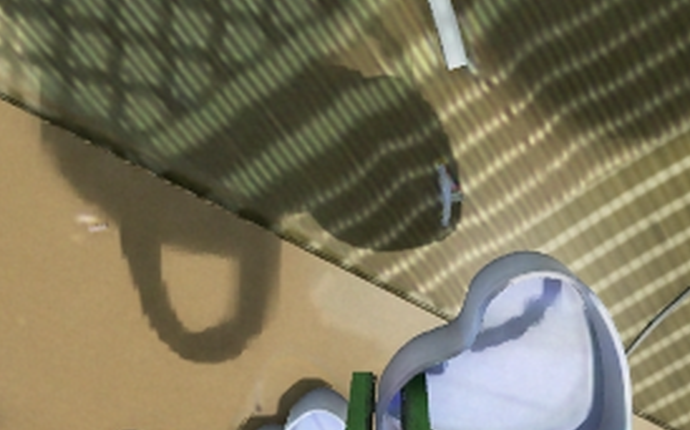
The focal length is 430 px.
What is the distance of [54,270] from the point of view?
267mm

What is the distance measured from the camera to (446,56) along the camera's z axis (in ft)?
0.697

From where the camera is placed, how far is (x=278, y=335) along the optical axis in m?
0.262

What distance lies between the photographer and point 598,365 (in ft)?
0.445

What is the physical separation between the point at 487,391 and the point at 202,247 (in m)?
0.174

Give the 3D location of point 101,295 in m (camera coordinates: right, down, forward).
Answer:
(-0.136, 0.048, 0.268)

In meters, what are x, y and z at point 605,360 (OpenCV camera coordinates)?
(0.089, 0.049, 0.132)

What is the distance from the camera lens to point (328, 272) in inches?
9.79

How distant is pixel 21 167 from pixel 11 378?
136 millimetres

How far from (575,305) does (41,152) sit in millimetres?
269

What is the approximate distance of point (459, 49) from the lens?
0.211 meters

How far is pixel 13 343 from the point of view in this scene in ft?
0.928

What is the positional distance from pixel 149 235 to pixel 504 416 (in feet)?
0.677

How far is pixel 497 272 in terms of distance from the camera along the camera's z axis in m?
0.127

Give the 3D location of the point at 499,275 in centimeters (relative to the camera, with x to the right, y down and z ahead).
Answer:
(4.9, 1.9, 12.4)

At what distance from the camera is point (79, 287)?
269 millimetres
